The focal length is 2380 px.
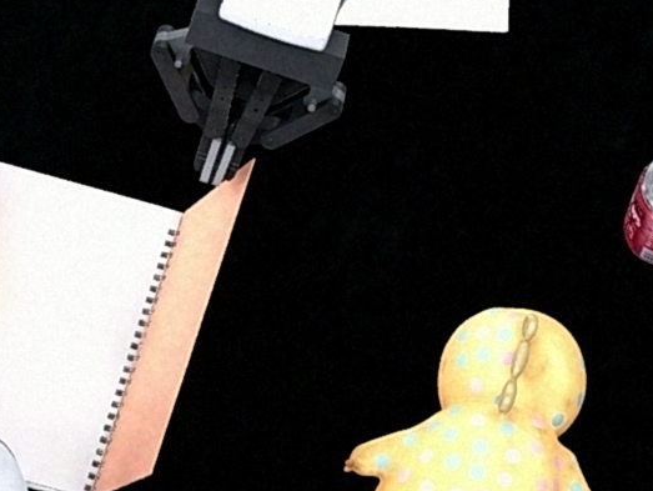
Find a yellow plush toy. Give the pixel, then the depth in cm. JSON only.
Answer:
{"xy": [432, 486], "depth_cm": 150.0}

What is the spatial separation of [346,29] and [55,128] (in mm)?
220

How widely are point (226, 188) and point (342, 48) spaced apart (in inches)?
8.45

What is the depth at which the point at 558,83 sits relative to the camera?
5.549 ft

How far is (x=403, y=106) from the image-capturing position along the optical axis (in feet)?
5.524

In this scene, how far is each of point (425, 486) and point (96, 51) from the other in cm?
41.5

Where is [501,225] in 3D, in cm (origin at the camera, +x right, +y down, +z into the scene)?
(12.1, -1.4, 165.4)

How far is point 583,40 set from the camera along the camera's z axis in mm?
1703

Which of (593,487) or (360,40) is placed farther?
(360,40)

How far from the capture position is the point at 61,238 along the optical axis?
163.8 cm

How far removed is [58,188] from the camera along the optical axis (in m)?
1.651

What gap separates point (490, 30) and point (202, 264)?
0.306m

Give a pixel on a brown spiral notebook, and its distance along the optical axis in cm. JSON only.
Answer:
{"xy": [19, 359], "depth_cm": 160.9}

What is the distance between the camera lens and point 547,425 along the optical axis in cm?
153.1

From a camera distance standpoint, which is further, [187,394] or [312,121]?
[187,394]

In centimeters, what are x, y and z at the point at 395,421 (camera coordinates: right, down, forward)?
(4.6, 11.9, 160.6)

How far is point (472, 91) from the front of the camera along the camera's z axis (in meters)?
1.688

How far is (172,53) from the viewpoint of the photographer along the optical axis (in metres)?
1.461
